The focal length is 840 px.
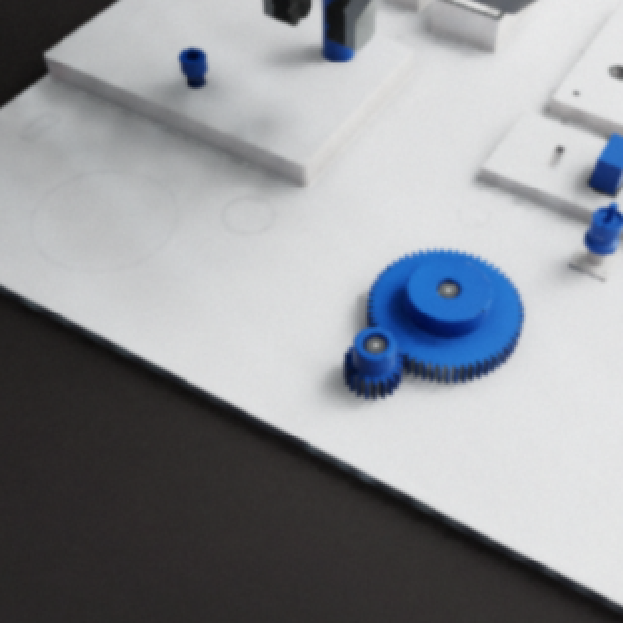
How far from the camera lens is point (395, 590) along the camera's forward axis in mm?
273

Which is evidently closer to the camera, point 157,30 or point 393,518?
point 393,518

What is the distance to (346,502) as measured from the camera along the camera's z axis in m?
0.294

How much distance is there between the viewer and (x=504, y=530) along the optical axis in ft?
0.913

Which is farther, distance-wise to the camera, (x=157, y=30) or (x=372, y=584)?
(x=157, y=30)

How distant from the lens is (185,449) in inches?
12.23

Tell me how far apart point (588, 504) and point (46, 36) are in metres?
0.371

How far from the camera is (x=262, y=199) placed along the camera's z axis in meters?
0.384

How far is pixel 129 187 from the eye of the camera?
0.390 metres

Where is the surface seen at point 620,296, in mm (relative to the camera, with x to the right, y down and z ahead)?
(131, -6, 343)

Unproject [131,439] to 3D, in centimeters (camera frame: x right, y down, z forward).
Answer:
(-6.4, 4.8, 31.4)

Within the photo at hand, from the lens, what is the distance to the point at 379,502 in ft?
0.964

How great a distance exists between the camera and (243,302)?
346mm

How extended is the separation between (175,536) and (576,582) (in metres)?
0.136

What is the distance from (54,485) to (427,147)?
226 mm

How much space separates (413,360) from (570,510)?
80 millimetres
